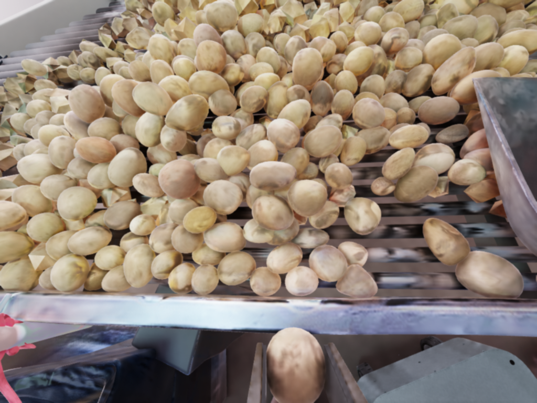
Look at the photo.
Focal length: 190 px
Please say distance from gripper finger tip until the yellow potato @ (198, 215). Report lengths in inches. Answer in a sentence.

The Euclidean distance from the gripper fingertips to the yellow potato @ (198, 215) is 6.4 inches.

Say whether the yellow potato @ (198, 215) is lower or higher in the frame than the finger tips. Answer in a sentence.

The yellow potato @ (198, 215) is higher in the frame.

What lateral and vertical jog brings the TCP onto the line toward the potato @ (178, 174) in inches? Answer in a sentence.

Lining the jaws up with the potato @ (178, 174) requires a translation of 4.7 inches to the left and 5.9 inches up.

